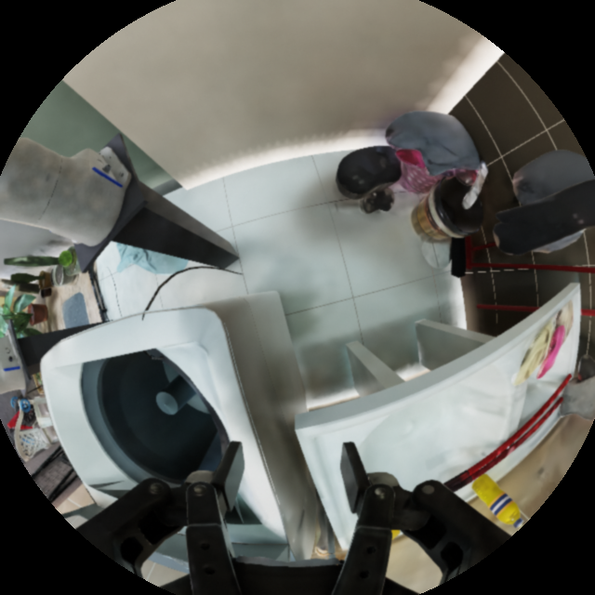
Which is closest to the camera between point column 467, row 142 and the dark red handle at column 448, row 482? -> the dark red handle at column 448, row 482
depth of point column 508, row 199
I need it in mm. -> The depth is 669 millimeters.
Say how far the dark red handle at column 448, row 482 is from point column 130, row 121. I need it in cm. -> Somewhere around 155.0 centimeters.
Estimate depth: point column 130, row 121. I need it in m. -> Roughly 0.489 meters from the viewpoint.
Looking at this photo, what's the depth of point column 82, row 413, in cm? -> Estimated at 34.8 centimeters.
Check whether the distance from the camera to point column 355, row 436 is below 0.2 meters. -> no
